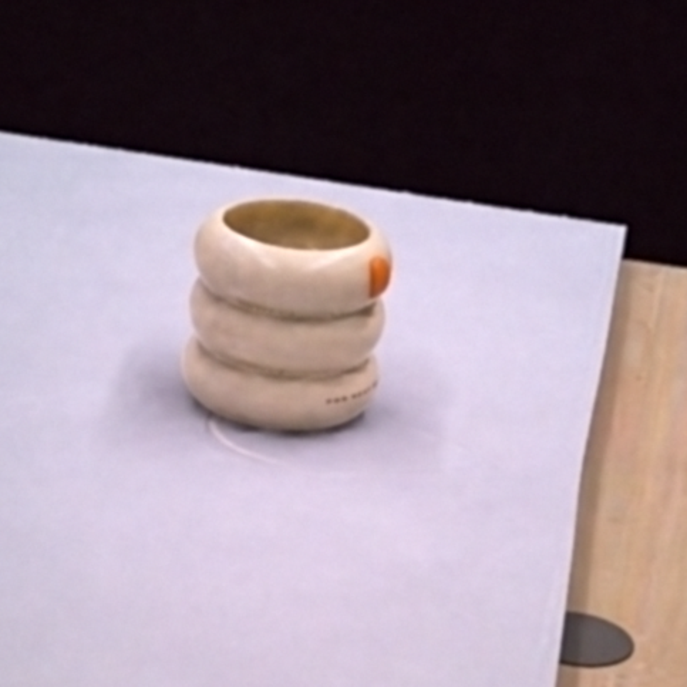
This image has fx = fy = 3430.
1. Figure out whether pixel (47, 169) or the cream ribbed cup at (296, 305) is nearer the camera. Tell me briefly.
The cream ribbed cup at (296, 305), it seems.
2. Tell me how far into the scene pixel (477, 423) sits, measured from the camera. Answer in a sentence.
It's about 1.81m away.
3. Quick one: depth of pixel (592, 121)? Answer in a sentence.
It's about 2.91m away.
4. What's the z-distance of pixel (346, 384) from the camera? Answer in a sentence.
It's 1.77m away.
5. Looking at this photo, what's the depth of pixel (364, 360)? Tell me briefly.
About 1.79m.
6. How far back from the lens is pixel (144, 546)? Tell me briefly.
1.62m, roughly.
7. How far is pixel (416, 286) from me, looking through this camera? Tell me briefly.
Estimated at 1.99m.
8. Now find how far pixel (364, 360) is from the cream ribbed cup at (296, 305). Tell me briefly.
Somewhere around 0.07m.
